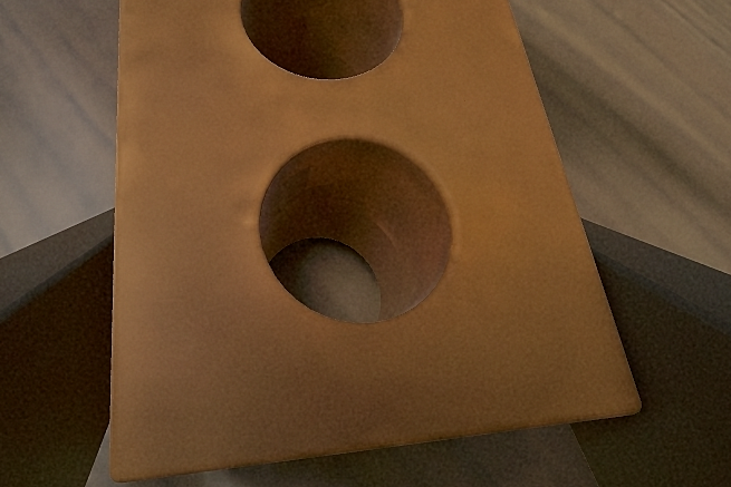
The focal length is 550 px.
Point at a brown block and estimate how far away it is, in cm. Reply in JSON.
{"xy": [237, 37], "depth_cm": 6.6}
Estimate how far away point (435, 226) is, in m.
0.06
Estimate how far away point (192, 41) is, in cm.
6.5
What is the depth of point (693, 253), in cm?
10.7
